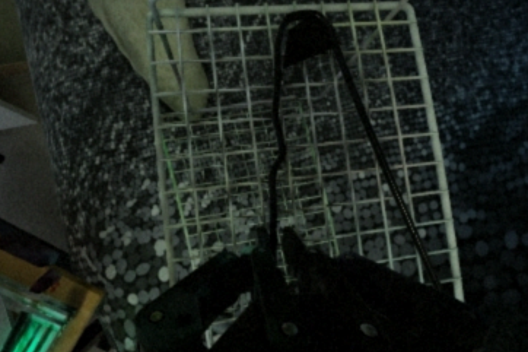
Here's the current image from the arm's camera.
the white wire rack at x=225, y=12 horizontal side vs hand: left
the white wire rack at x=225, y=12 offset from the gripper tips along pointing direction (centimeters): 8.0
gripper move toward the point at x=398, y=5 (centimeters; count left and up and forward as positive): (-12.7, 19.4, 9.6)
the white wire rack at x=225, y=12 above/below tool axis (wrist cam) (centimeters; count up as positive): 18.0
